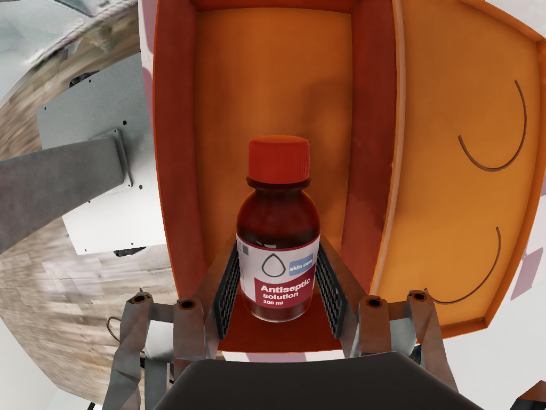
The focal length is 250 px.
- Between the point at (x=352, y=217) and the small red bottle at pixel (x=264, y=245), which is further from where the shot was taken?
A: the point at (x=352, y=217)
B: the small red bottle at pixel (x=264, y=245)
- A: the point at (x=352, y=217)
- Between the point at (x=67, y=173) and the point at (x=265, y=301), which is further from where the shot was taken?
A: the point at (x=67, y=173)
B: the point at (x=265, y=301)
- A: the point at (x=67, y=173)
- Between the point at (x=348, y=142) and the point at (x=90, y=164), which is further from where the shot was taken?
A: the point at (x=90, y=164)
B: the point at (x=348, y=142)
- A: the point at (x=90, y=164)
- Say the depth of the point at (x=289, y=158).
A: 5 cm
B: 3 cm
C: 11 cm
- C: 11 cm
- Can you tell how far the point at (x=393, y=117) is from the camera?
A: 38 cm
B: 10 cm
C: 73 cm
D: 20 cm
- B: 10 cm
- How far is the small red bottle at pixel (x=264, y=245) away from the point at (x=67, y=173)?
A: 15 cm
B: 51 cm
C: 27 cm
D: 8 cm
- B: 51 cm
